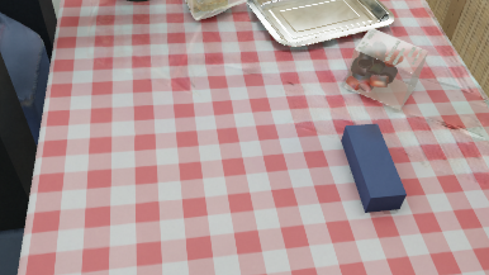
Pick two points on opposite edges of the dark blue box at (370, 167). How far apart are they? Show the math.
True size ≈ 5.8 cm
Opposite edges: (352, 174), (392, 160)
Apparent size = √((392 - 352)² + (174 - 160)²) = 42 px
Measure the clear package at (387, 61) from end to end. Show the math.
True size ≈ 10.6 cm
Opposite edges: (372, 98), (397, 38)
Apparent size = √((397 - 372)² + (98 - 38)²) = 65 px
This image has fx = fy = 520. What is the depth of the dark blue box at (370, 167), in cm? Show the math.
Depth = focal length × true size / apparent size = 520 × 5.8 / 42 = 71.8 cm
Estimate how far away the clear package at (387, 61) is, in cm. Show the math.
Depth = focal length × true size / apparent size = 520 × 10.6 / 65 = 84.8 cm
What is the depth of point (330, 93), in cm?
85.0
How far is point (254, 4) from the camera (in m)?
0.98
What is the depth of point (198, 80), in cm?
84.0
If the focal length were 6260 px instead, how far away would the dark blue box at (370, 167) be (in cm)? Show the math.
Depth = focal length × true size / apparent size = 6260 × 5.8 / 42 = 864.5 cm
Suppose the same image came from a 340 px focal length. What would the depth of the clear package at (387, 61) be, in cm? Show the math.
Depth = focal length × true size / apparent size = 340 × 10.6 / 65 = 55.4 cm
